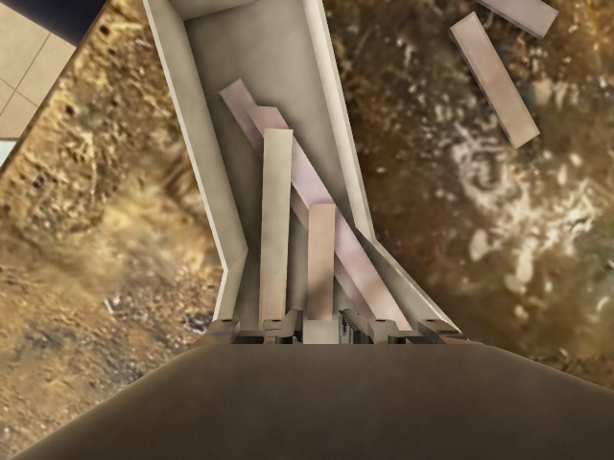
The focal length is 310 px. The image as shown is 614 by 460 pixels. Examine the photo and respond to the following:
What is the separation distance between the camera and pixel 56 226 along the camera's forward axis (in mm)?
193

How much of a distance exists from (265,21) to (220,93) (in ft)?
0.154

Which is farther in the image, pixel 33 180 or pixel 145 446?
pixel 33 180

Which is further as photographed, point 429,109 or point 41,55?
point 41,55

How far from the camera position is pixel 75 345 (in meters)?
0.204

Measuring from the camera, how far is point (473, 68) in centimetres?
17.6

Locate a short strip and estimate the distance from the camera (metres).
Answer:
(516, 122), 0.180 metres

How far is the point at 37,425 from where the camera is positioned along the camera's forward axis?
0.213 m

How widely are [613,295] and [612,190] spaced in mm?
68

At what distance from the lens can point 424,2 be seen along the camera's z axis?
0.571 ft

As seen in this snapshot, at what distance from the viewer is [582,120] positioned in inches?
7.21

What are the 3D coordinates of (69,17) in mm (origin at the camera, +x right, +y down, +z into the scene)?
(-349, -312, 453)

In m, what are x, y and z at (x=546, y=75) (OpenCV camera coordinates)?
(0.139, -0.090, 0.179)

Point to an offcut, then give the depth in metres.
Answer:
(321, 228), 0.180 metres

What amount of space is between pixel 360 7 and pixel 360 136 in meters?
0.071

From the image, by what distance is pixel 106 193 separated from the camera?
7.47 inches

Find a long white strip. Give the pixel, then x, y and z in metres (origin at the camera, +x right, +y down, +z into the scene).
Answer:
(232,93), at (-0.042, -0.078, 0.175)

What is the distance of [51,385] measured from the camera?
8.22 inches

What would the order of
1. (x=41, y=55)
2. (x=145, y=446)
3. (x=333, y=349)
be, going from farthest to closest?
1. (x=41, y=55)
2. (x=333, y=349)
3. (x=145, y=446)

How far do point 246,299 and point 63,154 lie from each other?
0.141m
